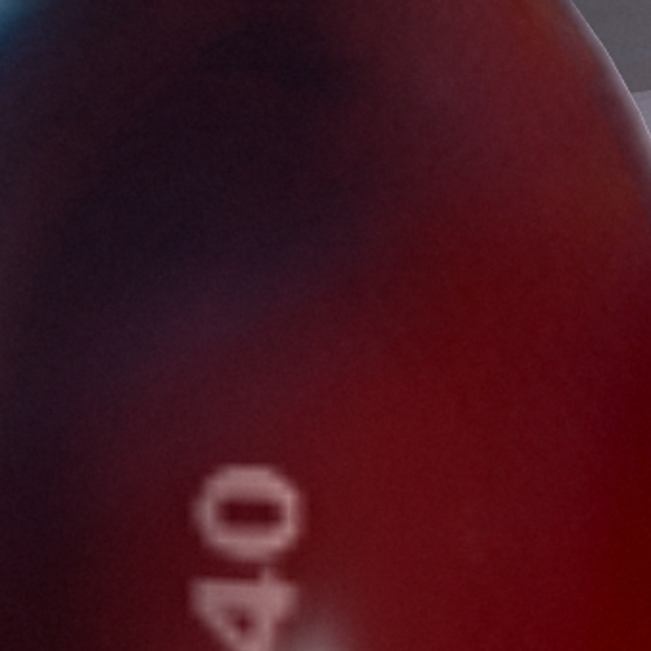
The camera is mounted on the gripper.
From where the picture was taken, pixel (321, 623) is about 2.6 inches away.
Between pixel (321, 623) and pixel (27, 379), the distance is 0.9 inches.
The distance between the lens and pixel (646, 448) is 2.9 inches.
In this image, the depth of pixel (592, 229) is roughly 3.1 inches.
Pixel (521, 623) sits 2.7 inches from the camera.
